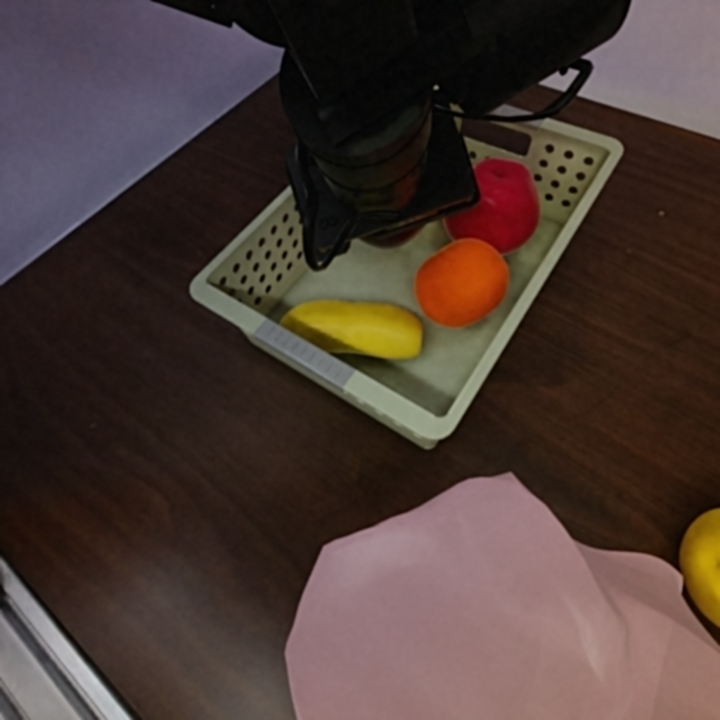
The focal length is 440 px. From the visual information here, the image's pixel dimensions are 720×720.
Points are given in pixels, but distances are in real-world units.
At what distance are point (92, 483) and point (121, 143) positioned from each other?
1.388ft

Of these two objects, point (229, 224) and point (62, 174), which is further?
point (62, 174)

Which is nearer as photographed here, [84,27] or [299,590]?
[299,590]

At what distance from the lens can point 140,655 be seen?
0.283 metres

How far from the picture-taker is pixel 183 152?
523mm

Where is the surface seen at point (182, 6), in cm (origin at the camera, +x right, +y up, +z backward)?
(-4.4, 8.8, -11.1)

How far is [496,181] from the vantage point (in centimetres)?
35.1

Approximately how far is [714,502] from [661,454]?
41 millimetres

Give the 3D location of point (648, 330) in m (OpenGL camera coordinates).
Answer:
(0.239, 0.025, -0.366)

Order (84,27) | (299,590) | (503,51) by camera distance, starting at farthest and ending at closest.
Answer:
(84,27)
(299,590)
(503,51)

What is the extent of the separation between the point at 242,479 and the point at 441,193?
0.243 m

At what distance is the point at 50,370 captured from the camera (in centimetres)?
39.2

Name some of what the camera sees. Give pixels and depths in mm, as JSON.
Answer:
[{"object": "short banana", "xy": [381, 335], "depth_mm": 338}, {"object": "orange", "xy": [461, 301], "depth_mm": 323}]

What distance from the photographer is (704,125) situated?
492 mm

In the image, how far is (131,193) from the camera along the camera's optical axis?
1.627ft

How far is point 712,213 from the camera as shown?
0.420 m

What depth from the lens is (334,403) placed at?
35.6 centimetres

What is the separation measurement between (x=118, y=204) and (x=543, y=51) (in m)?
0.471
